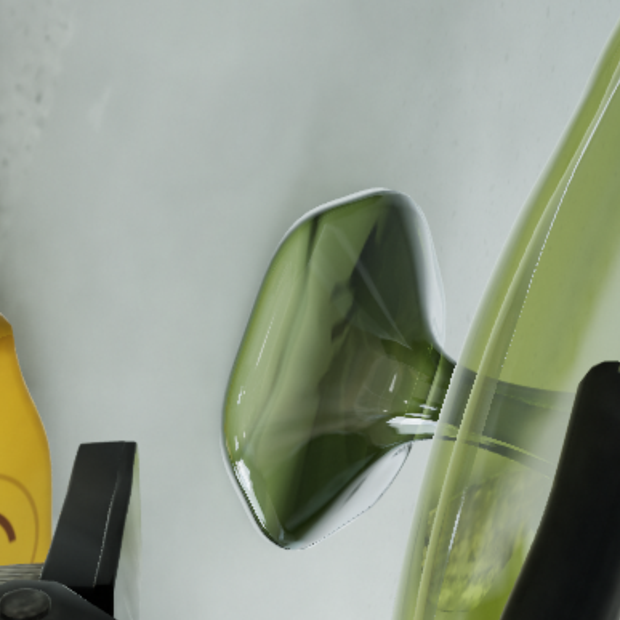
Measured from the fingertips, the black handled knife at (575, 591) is 95 millimeters away.
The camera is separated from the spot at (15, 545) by 291 millimeters.
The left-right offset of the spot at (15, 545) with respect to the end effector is 81 millimeters to the left.
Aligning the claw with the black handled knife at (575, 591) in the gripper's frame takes 37 millimeters to the right and 58 millimeters down.
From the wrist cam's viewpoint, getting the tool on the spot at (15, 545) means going down.
